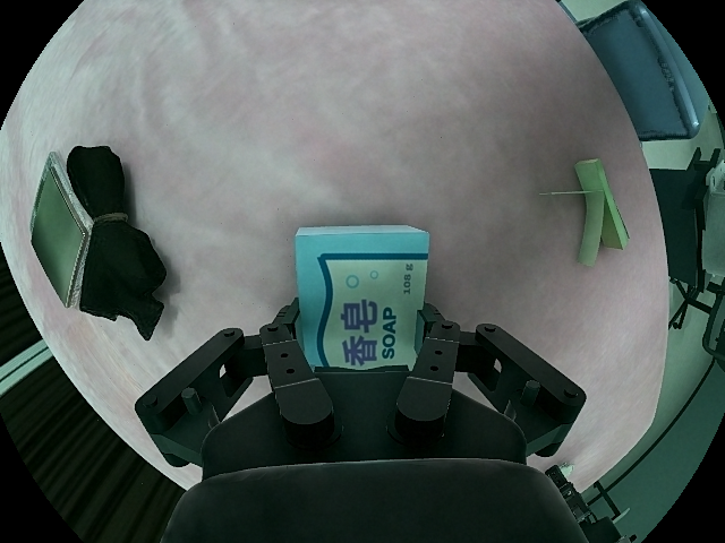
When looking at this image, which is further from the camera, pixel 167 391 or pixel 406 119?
pixel 406 119

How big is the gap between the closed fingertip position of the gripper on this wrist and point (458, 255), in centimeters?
7.0

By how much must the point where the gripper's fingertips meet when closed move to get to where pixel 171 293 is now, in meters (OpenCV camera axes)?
(-0.134, -0.008, 0.008)

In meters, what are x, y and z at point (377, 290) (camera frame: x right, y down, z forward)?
(0.007, 0.009, 0.125)

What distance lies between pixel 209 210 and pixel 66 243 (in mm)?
161

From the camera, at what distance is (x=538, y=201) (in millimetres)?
149

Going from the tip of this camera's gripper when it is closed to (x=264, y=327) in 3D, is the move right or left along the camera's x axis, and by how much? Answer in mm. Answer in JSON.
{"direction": "left", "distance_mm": 39}

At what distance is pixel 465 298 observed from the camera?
0.540ft

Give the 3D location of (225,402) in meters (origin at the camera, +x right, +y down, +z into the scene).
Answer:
(-0.052, 0.050, 0.084)

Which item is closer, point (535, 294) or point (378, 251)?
point (378, 251)

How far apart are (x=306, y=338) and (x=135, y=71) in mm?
239

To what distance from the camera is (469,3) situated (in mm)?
109

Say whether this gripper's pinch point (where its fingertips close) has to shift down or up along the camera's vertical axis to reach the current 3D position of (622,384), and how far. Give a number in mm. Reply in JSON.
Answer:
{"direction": "down", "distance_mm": 123}

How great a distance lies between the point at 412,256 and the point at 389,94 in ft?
0.31

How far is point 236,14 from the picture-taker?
10.7 cm

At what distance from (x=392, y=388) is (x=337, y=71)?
0.529ft

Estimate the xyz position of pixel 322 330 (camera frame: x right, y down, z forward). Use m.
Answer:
(-0.020, 0.030, 0.130)

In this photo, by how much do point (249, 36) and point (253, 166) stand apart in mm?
94

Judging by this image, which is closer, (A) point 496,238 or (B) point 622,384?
(A) point 496,238

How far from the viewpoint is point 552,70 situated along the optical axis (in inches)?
4.79

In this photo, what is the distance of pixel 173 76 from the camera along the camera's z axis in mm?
117

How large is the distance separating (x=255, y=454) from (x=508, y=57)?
235 mm

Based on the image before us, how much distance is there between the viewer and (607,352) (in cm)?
18.9

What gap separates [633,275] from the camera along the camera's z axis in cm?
16.7

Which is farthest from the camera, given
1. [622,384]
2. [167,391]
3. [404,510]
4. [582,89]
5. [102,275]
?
[622,384]

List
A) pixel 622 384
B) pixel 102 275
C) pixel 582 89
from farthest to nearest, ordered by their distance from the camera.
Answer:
pixel 622 384, pixel 582 89, pixel 102 275

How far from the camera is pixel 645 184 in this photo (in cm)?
14.3
